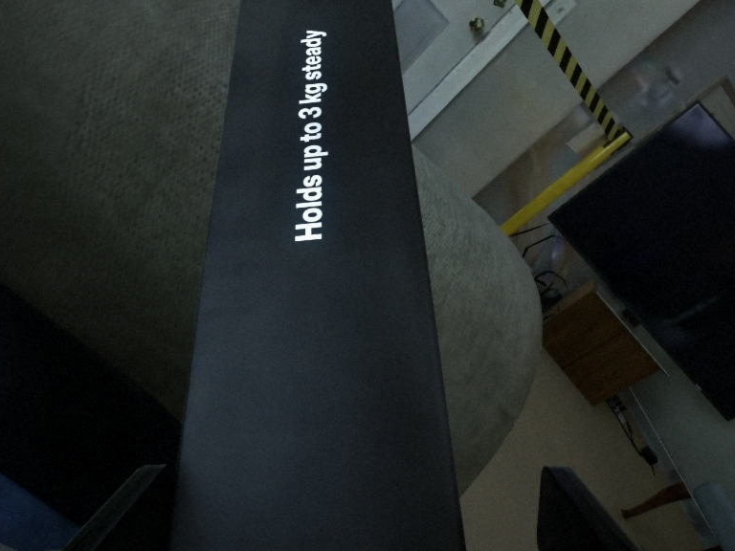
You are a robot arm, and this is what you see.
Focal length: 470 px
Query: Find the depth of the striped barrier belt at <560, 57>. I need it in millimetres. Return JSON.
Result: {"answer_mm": 1471}
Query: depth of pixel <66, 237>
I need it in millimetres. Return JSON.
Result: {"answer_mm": 249}
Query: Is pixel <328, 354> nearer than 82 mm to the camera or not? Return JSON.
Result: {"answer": false}
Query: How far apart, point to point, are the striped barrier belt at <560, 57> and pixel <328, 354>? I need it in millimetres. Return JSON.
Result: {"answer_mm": 1643}
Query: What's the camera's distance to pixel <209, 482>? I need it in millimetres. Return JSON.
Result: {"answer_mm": 108}
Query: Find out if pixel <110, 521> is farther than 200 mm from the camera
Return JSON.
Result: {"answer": false}
